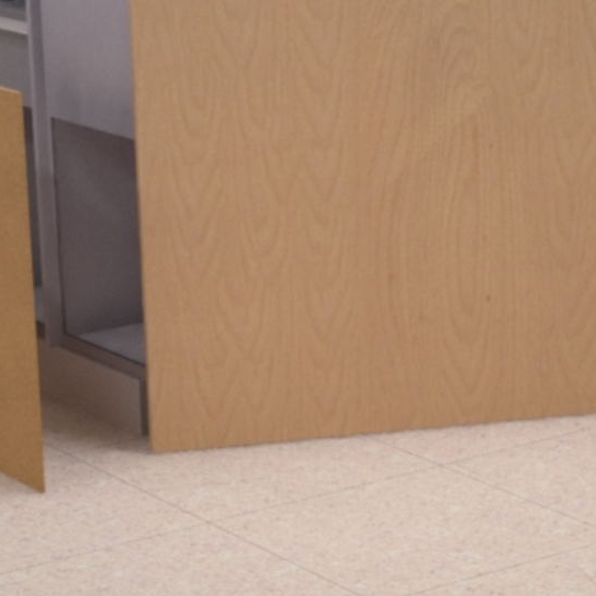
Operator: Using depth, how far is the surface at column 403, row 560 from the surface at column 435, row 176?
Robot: 0.54m
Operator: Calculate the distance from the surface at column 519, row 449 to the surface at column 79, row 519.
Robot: 0.52m
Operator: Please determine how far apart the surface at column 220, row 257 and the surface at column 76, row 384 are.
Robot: 0.33m
